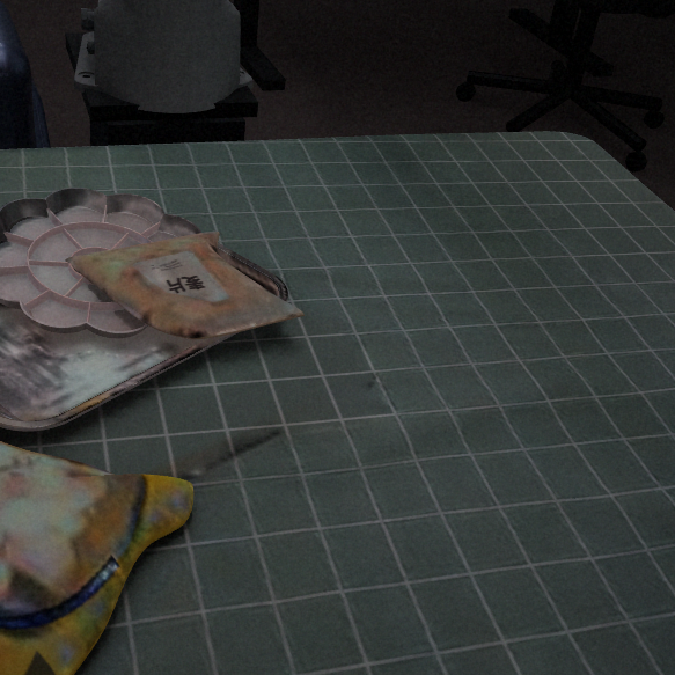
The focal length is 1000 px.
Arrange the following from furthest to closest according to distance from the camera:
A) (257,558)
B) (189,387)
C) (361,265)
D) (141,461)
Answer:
1. (361,265)
2. (189,387)
3. (141,461)
4. (257,558)

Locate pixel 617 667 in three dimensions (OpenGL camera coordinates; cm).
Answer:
(14.7, -17.4, -52.6)

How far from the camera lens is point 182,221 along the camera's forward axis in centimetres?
80.4

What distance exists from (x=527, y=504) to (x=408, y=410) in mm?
107

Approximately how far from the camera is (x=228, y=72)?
3.411 ft

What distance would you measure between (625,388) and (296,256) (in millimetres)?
282

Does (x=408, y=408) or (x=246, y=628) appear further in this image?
(x=408, y=408)

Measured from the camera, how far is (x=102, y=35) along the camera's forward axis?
99.0 centimetres

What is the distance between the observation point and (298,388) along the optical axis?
686mm

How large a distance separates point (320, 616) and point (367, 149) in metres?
0.588

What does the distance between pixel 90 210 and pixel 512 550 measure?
437mm

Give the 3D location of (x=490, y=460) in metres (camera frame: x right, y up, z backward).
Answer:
(0.099, -0.079, -0.649)

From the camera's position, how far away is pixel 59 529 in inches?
20.52

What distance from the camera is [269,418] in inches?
25.88

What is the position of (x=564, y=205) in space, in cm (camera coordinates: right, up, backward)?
(21.8, 12.7, -96.2)

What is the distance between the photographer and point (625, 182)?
3.349ft

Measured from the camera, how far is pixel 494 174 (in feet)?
3.282

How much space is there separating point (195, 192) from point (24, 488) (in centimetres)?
41.7

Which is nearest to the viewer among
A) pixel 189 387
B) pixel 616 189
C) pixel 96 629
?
pixel 96 629

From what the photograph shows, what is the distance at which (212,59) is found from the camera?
39.79 inches

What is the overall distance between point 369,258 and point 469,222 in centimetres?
12.4

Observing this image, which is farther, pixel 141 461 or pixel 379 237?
pixel 379 237
